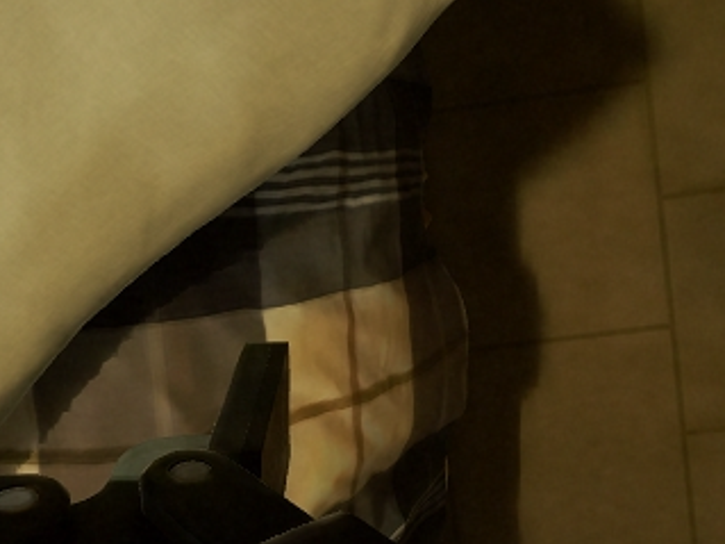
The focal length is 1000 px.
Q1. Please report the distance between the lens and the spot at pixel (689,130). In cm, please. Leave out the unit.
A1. 120.6

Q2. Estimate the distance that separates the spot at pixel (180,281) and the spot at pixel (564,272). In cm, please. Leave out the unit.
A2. 74.4

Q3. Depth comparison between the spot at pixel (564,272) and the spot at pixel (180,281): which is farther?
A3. spot at pixel (564,272)

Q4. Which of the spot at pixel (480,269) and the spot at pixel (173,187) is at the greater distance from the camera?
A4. spot at pixel (480,269)

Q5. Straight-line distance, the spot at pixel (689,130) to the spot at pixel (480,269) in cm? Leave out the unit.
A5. 30.5

